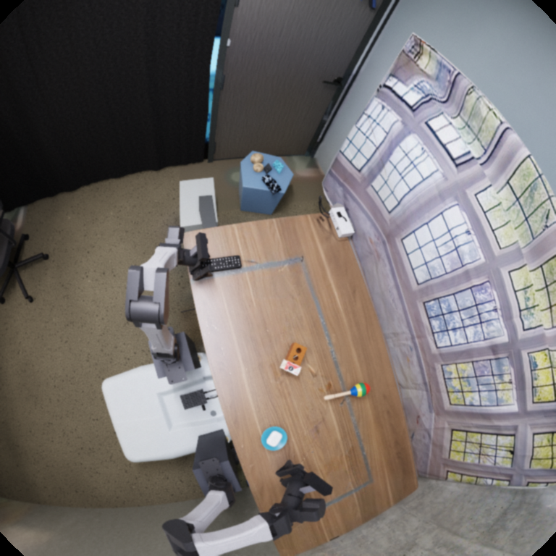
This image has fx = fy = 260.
[request] Checking: how far is the blue hexagonal block at (267, 203) from my camera right now (centimeters)? Reply in plain English.
[reply] 195.0cm, roughly.
[request] From where this photo was taken, how far away is the white box at (339, 213) (centimeters)? Reply in plain English.
[reply] 115.2cm, roughly.
[request] Depth check: is the blue round disc at (265, 435) in front of the point at (129, 172) from the camera's point of view?
[reply] Yes
